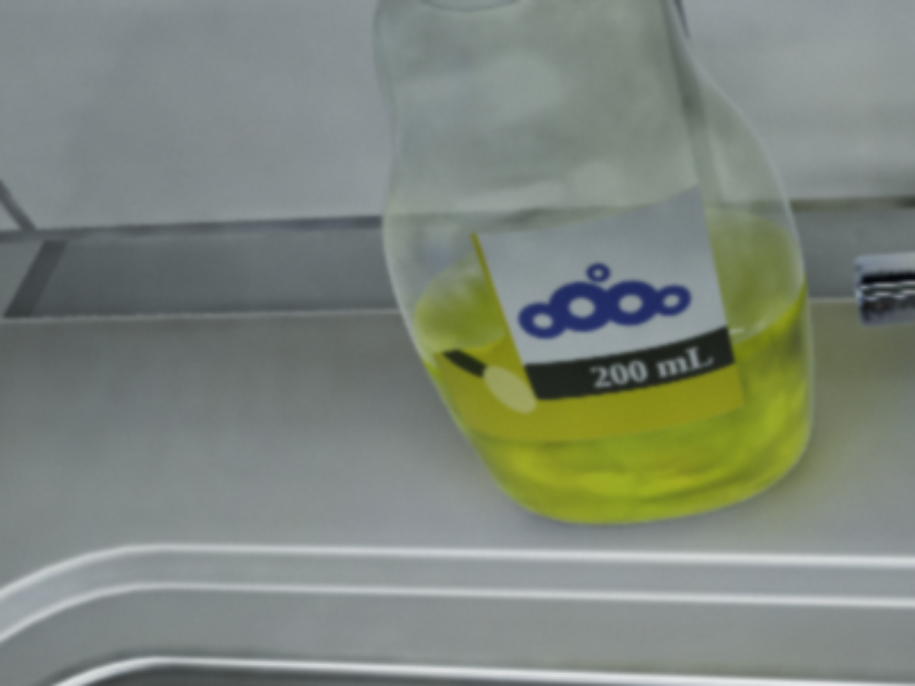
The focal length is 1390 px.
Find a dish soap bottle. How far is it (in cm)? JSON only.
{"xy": [523, 201], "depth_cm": 22.7}
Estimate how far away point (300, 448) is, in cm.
33.2
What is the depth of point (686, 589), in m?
0.295
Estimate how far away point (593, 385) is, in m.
0.257
